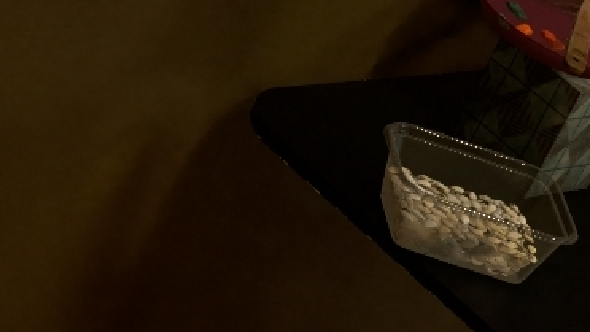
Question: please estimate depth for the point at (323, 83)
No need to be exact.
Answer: 3.5 m

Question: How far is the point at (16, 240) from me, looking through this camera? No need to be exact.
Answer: 3.3 m

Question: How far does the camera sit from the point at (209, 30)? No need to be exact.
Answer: 3.3 m

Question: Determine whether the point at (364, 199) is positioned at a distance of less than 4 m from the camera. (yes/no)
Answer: yes

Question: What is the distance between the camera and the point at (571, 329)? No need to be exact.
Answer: 3.2 m

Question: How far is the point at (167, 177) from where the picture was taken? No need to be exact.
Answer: 3.4 m

